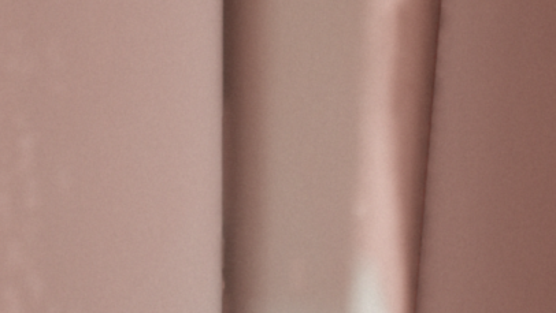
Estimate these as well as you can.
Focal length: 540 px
Please tell me the depth of the surface at 288,289 as seen from the camera.
Answer: The camera sees the surface at 288,289 at a depth of 180 millimeters.
Please tell me the depth of the surface at 314,114 as seen from the camera.
Answer: The camera sees the surface at 314,114 at a depth of 167 millimeters.
Please tell me the depth of the surface at 107,114 as seen from the camera.
Answer: The camera sees the surface at 107,114 at a depth of 72 millimeters.
Please tell me the depth of the surface at 277,222 as seen from the camera.
Answer: The camera sees the surface at 277,222 at a depth of 175 millimeters.
Please tell me the depth of the surface at 541,148 as seen from the camera.
Answer: The camera sees the surface at 541,148 at a depth of 89 millimeters.
Please tell me the depth of the surface at 221,256 as seen from the camera.
Answer: The camera sees the surface at 221,256 at a depth of 177 millimeters.
The surface at 322,248 is how far from the camera?
Answer: As far as I can tell, the surface at 322,248 is 176 millimeters from the camera.
Give an estimate of the distance between the surface at 288,289 and the surface at 107,114.
Answer: The distance of the surface at 288,289 from the surface at 107,114 is about 122 millimeters.
